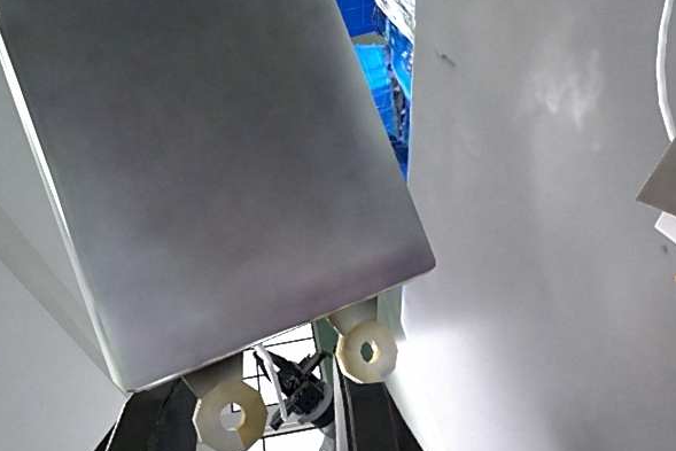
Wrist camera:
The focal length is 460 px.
**Question:** How far in the gripper's pointing direction does pixel (674, 147) lie beyond the fingertips?
**Answer:** Around 9 centimetres forward.

**Question:** distance left right from fingers to pixel (674, 147)?
**Answer:** Best guess: 15 centimetres right.

